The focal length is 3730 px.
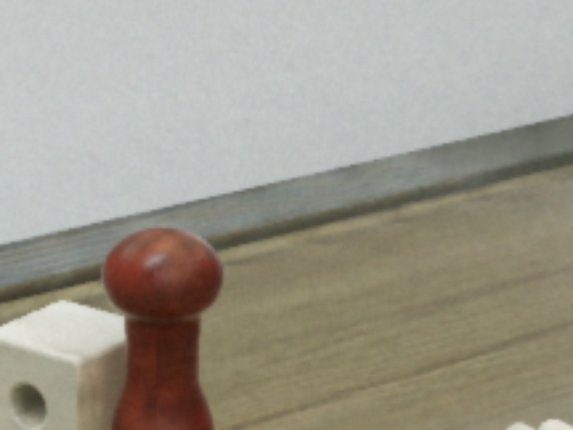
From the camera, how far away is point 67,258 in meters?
1.086

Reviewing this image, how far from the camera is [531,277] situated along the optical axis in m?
1.076

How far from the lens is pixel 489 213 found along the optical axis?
112.9 cm

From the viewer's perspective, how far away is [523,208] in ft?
3.723

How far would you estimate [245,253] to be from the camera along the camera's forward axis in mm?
1092

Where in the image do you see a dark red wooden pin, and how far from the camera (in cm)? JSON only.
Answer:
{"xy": [152, 274], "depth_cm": 82.9}

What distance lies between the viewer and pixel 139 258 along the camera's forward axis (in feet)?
2.728

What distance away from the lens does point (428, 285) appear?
1.068 m

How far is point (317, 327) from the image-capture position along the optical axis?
1034 millimetres
